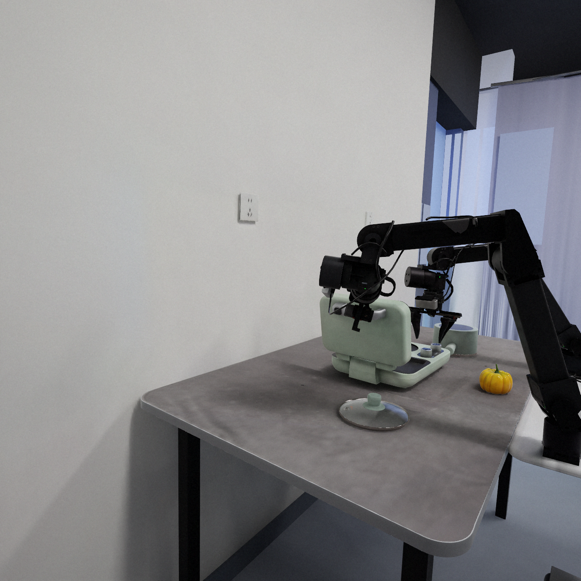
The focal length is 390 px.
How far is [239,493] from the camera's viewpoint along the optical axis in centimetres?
131.4

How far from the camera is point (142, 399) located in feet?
3.06

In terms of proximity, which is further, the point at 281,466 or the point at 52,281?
the point at 52,281

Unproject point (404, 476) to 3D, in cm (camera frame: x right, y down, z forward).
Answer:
(19.2, 31.3, 65.0)

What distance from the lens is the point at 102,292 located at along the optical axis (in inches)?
34.15

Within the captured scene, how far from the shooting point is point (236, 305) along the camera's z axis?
121.7 cm

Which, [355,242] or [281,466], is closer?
[281,466]

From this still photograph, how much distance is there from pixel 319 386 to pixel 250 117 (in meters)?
0.83

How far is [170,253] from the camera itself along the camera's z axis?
1.00m

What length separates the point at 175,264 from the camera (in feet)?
3.34

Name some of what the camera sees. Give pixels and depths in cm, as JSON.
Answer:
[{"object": "yellow pumpkin", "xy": [489, 378], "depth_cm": 103.2}, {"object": "lid", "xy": [384, 420], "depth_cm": 82.4}]

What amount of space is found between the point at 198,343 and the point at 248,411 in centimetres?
30.5

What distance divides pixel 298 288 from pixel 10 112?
998 millimetres

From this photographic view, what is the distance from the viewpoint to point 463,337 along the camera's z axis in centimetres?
138.1

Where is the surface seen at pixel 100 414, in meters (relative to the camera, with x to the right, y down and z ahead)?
(-0.437, 0.285, 0.891)

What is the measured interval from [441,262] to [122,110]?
92.3 cm

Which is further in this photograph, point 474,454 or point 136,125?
point 136,125

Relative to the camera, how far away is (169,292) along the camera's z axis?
3.313ft
